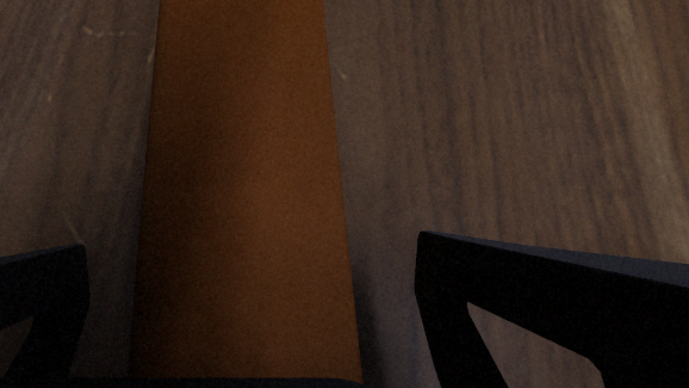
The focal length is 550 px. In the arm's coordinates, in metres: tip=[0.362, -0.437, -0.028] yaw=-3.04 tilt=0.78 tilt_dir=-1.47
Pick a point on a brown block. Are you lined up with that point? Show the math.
Brown block: pixel (260, 51)
Going straight down, the gripper lands at: (251, 269)
Offset right in the image ~ 0.001 m
Offset up in the image ~ 0.042 m
Image right, in the arm's axes = (cos(yaw), sin(yaw)) = (cos(-3.04), sin(-3.04)) = (-0.995, -0.101)
Image up, in the arm's axes = (-sin(yaw), cos(yaw)) = (0.101, -0.995)
Move = offset right * image right + offset up * image up = 0.001 * (-0.995, -0.101) + 0.042 * (0.101, -0.995) = (0.003, -0.042) m
Target = tip + move = (0.362, -0.437) + (0.003, -0.042) = (0.365, -0.479) m
Length of the move = sqrt(0.003**2 + (-0.042)**2) = 0.042 m
Lined up (within 0.02 m)? 0.042 >= 0.02, so no
